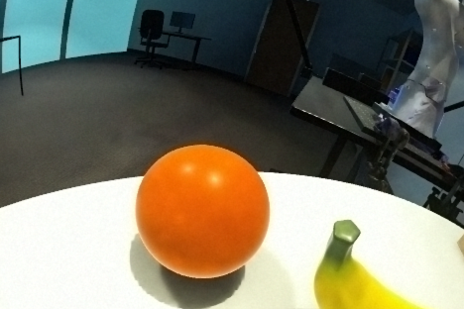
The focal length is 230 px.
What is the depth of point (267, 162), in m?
1.901
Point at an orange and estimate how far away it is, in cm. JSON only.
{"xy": [177, 197], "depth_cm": 8.8}
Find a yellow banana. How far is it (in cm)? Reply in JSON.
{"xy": [341, 299], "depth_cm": 8.5}
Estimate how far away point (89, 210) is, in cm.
13.3
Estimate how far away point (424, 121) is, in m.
0.453
